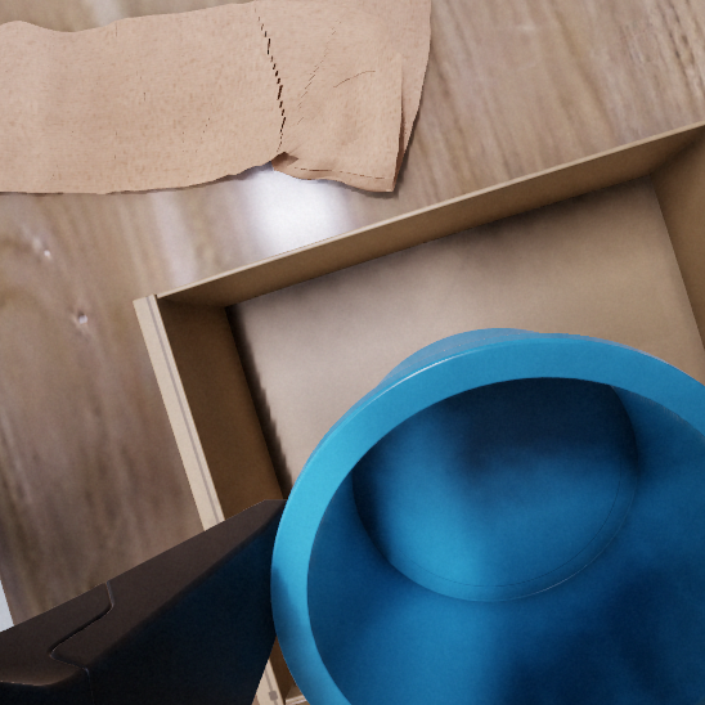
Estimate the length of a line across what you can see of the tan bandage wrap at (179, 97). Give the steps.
Physical size ≈ 7.3 cm
Edges: (179, 13), (181, 186)
Size in pixels = √((181 - 179)² + (186 - 13)²) = 173 px
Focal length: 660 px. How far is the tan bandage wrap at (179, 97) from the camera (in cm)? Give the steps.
Depth = focal length · physical size / size in pixels = 660 · 7.3 / 173 = 27.8 cm
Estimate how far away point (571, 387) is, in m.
0.128
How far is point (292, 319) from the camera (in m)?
0.277
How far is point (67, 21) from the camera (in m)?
0.281
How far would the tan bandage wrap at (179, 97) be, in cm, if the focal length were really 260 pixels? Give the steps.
Depth = focal length · physical size / size in pixels = 260 · 7.3 / 173 = 11.0 cm
